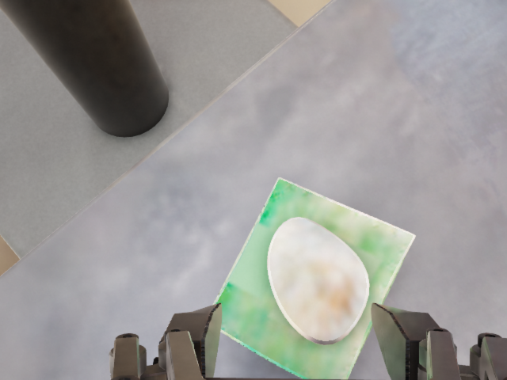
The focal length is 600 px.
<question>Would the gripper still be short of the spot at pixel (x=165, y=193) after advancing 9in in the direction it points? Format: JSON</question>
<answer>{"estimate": false}</answer>
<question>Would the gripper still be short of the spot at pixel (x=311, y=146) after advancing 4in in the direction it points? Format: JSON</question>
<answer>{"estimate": true}</answer>
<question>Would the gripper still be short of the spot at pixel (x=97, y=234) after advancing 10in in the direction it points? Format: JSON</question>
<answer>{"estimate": false}</answer>
